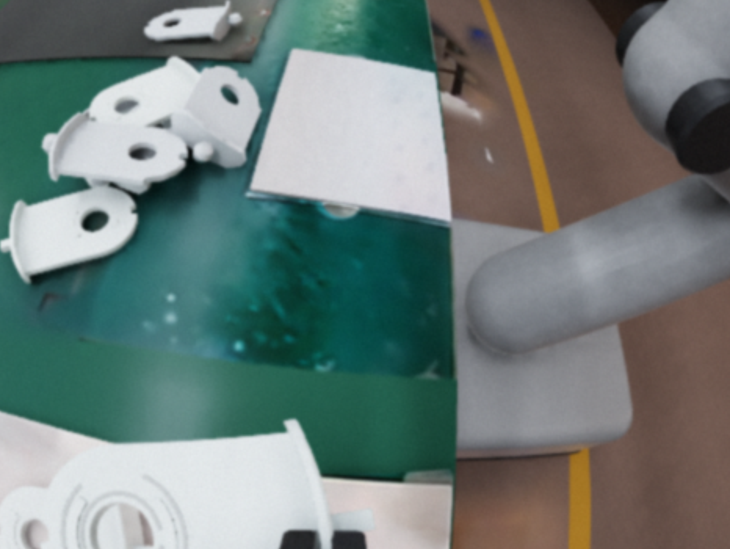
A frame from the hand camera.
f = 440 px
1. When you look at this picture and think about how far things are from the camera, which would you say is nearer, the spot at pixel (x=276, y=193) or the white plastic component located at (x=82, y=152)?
The white plastic component located at (x=82, y=152) is in front.
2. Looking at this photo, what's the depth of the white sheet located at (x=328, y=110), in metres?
It's 0.325 metres away.
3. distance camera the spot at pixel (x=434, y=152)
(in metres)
0.323 metres, roughly.
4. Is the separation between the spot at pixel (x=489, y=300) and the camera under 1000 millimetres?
yes
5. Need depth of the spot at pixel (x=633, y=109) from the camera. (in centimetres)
Close to 34.3 centimetres.
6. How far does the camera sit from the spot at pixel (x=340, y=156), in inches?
It's 11.9 inches away.
